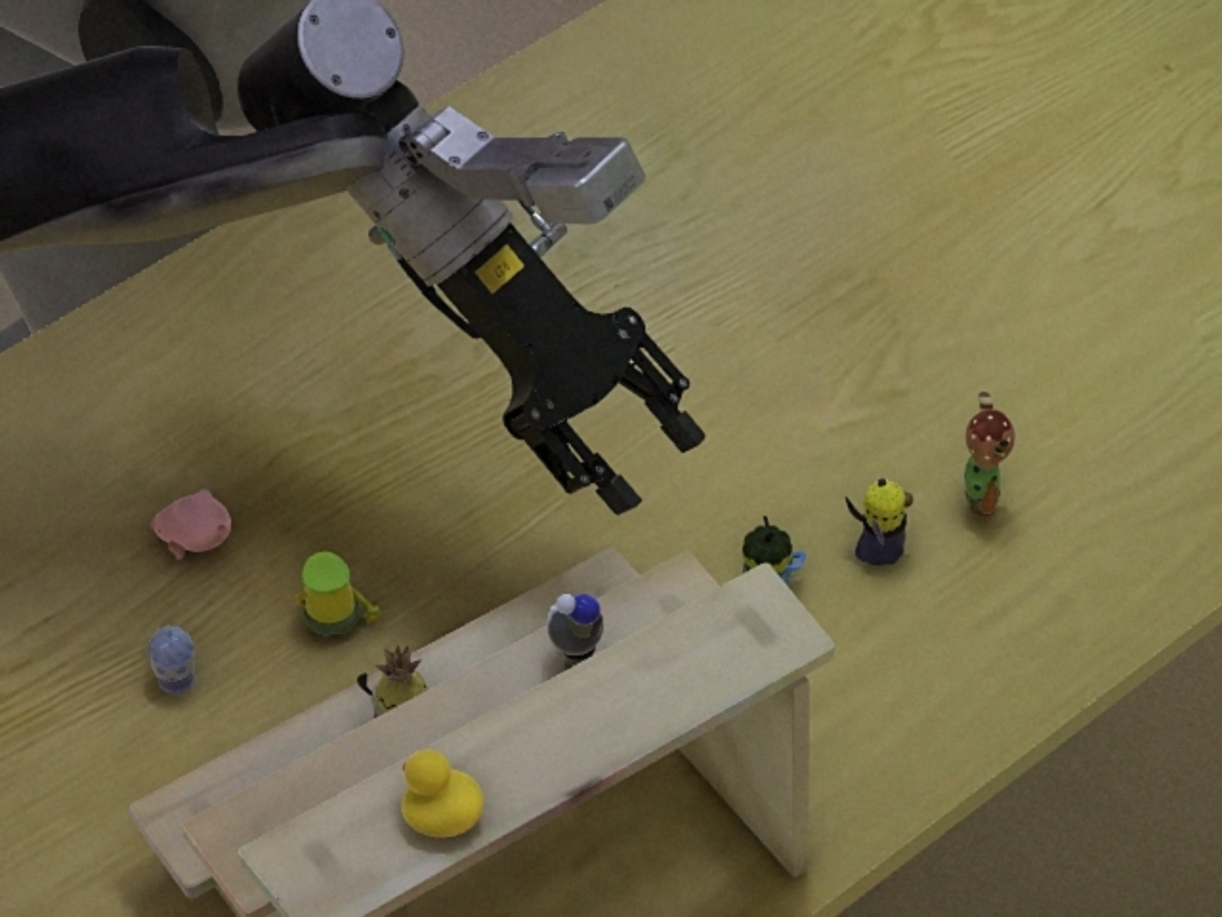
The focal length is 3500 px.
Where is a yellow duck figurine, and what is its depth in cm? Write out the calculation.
Position in the image: (459, 807)
Edge pixels: (442, 756), (442, 836)
Size in the image = 836 - 756 = 80 px
True size ≈ 3.6 cm
Depth = focal length · true size / size in the image = 3500 · 3.6 / 80 = 157.5 cm
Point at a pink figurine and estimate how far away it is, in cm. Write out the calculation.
Position in the image: (209, 520)
Edge pixels: (162, 540), (225, 509)
Size in the image = √((225 - 162)² + (540 - 509)²) = 70 px
True size ≈ 3.8 cm
Depth = focal length · true size / size in the image = 3500 · 3.8 / 70 = 190.0 cm
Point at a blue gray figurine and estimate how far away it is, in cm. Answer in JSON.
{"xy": [564, 623], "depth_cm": 170.3}
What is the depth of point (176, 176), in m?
1.72
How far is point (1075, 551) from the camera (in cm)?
193.1
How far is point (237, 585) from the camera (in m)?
1.91
